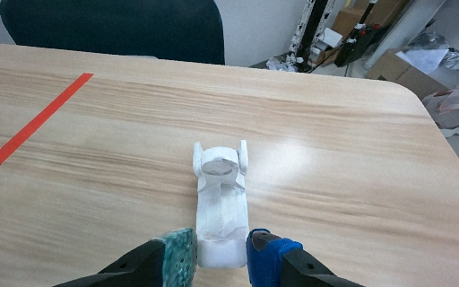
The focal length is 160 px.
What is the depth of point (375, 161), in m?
0.18
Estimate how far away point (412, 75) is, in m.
1.17
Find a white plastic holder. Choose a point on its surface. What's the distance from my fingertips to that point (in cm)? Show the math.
Where the fingertips would meet: pixel (223, 233), depth ≈ 8.6 cm
White plastic holder: pixel (219, 193), depth ≈ 11.0 cm
Ahead = object depth - fingertip depth = 11.0 - 8.6 = 2.4 cm
Right of the fingertips ≈ -0.4 cm
Down from the fingertips ≈ -1.5 cm
Total distance = sqrt(ahead^2 + right^2 + down^2) = sqrt(2.4^2 + (-0.4)^2 + (-1.5)^2) = 2.9 cm
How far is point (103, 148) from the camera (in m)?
0.20
